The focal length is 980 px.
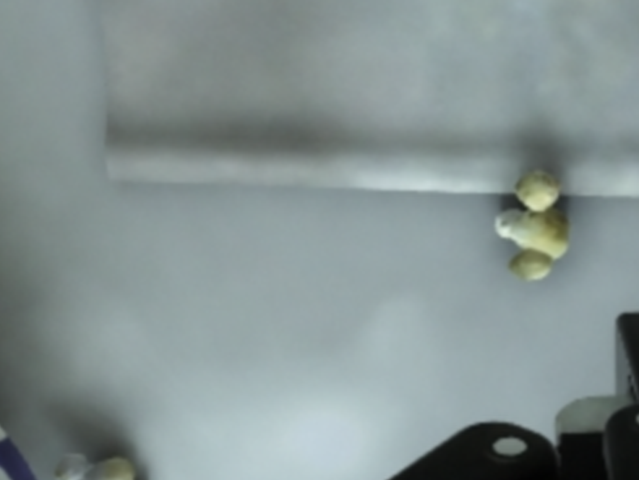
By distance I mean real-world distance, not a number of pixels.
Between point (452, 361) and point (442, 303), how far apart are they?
0.055 feet

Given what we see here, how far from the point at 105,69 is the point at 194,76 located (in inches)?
0.81

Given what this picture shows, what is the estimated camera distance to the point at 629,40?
0.220 metres

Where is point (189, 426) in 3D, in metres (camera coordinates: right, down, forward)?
(-0.034, 0.050, 0.274)

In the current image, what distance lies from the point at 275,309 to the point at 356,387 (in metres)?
0.030

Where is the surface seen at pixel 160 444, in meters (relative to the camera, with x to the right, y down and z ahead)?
(-0.041, 0.055, 0.277)

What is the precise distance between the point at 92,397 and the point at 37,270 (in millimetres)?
37

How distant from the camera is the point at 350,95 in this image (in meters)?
0.235

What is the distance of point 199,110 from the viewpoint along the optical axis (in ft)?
0.797

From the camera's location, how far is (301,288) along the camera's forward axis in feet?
0.840

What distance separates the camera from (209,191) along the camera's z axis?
0.825 ft

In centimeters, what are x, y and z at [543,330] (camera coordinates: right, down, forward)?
(5.8, 2.4, 25.0)

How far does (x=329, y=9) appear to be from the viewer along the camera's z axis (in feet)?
0.754

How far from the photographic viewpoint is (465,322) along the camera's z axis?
0.828 ft

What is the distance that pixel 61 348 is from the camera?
27.2 centimetres

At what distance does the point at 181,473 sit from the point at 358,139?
0.108 metres

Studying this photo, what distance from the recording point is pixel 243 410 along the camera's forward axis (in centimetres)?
27.0
